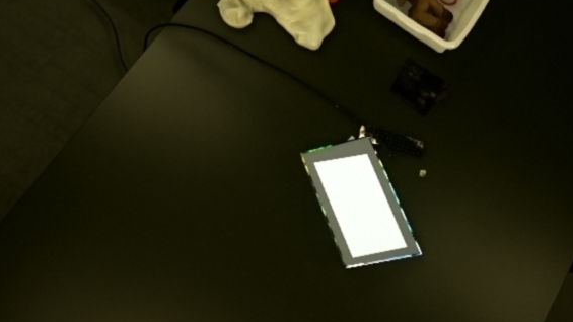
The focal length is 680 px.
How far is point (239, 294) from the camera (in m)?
1.568
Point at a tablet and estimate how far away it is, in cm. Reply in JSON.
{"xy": [347, 189], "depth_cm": 161.2}
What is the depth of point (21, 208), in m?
1.535
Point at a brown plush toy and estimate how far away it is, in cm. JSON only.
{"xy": [438, 21], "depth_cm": 180.4}
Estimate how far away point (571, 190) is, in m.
1.787
